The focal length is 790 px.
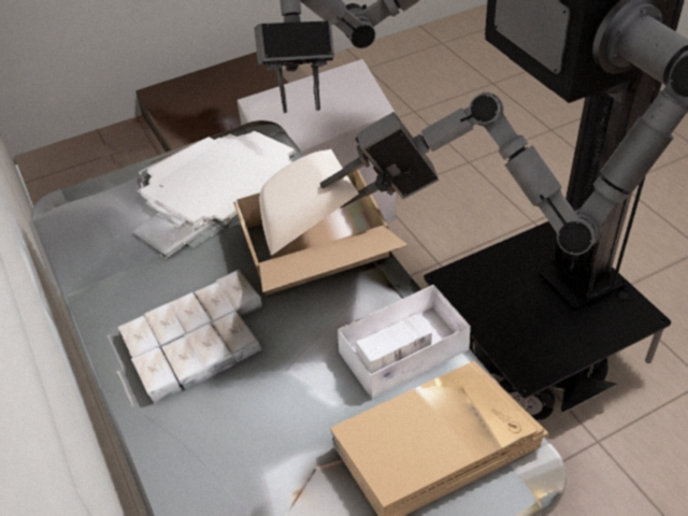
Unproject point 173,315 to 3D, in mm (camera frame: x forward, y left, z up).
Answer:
(1472, 318, -107)

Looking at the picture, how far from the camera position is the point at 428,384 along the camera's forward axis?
1290mm

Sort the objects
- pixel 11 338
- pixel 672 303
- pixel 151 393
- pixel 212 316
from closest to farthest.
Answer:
pixel 11 338
pixel 151 393
pixel 212 316
pixel 672 303

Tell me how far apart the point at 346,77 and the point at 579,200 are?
1047 mm

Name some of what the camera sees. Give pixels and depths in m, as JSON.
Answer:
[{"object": "card", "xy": [234, 287], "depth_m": 1.512}, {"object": "puffy cream pouch", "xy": [283, 208], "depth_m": 1.470}, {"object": "white open box", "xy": [435, 312], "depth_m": 1.473}]

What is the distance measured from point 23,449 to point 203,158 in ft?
4.122

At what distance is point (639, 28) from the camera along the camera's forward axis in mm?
1386

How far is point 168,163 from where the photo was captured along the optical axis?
1790 mm

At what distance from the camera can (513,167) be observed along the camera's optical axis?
138.0 cm

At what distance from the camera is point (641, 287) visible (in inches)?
106.35

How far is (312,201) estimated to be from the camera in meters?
1.449

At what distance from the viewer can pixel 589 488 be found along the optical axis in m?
2.188

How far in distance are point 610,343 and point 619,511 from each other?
1.499ft

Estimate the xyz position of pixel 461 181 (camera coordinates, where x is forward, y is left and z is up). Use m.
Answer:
(3.142, -0.469, 0.306)

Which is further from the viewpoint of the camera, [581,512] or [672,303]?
[672,303]

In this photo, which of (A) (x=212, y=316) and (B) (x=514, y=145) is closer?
(B) (x=514, y=145)

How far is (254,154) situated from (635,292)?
118.2 cm

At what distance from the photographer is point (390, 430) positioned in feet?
4.046
